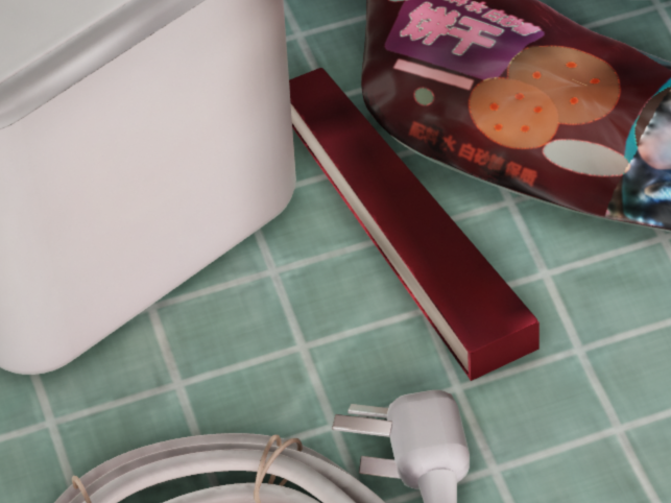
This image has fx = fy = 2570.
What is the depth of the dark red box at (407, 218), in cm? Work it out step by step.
Actual size ≈ 3.0 cm
Edge pixels: (373, 243), (435, 199)
Size in pixels = √((435 - 373)² + (243 - 199)²) = 76 px
Depth = focal length × actual size / size in pixels = 2570 × 3.0 / 76 = 101.4 cm
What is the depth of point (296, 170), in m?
1.016
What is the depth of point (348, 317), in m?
0.968
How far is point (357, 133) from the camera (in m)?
1.005
